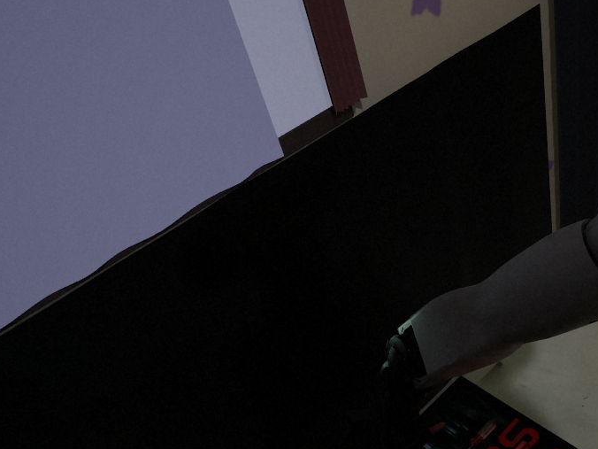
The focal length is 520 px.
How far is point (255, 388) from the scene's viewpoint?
0.814m

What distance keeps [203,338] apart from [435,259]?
485 millimetres

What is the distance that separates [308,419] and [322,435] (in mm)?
64

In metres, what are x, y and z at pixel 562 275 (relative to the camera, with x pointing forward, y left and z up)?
(0.532, -0.274, -0.053)

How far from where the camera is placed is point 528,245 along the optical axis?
1.168 meters

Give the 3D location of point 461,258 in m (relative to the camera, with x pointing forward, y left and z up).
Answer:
(1.041, -0.329, -0.068)

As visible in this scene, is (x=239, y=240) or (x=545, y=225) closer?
(x=239, y=240)

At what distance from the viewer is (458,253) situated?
1.030 meters

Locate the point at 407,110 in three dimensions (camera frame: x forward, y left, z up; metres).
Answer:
(0.835, -0.175, 0.184)

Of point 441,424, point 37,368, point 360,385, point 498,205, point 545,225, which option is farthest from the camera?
point 545,225

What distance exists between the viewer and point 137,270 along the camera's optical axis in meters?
0.647

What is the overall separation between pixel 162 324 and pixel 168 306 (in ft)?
0.084

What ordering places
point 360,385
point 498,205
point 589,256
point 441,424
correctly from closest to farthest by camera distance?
point 589,256, point 441,424, point 360,385, point 498,205

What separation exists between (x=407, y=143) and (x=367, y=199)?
118 millimetres

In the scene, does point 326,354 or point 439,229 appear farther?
point 439,229

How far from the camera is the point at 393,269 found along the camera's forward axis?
3.036ft

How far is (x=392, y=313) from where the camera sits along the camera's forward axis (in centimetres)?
96.0

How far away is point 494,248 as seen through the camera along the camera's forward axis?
3.620 feet

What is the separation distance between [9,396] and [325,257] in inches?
18.03

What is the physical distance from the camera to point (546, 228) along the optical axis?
119.6 cm

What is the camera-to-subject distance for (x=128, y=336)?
664 mm

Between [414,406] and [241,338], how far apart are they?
0.278m

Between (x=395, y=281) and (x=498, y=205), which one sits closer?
(x=395, y=281)
